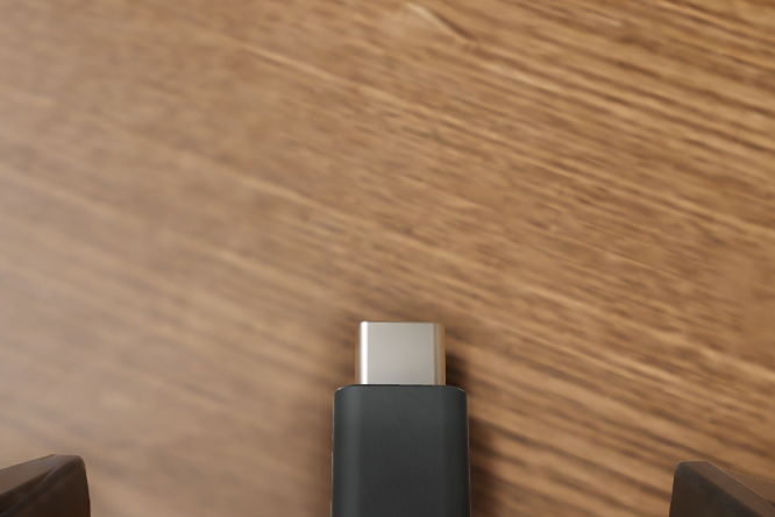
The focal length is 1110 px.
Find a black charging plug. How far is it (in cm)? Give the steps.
Position in the image: (404, 457)
Endpoints: (331, 467), (469, 467)
Span in pixels = 469 - 331 = 138 px
Actual span ≈ 1.2 cm
Depth = focal length * actual span / span in pixels = 1110 * 1.2 / 138 = 9.7 cm
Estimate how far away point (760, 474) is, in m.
0.101
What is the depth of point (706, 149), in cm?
11.6
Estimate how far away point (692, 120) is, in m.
0.118
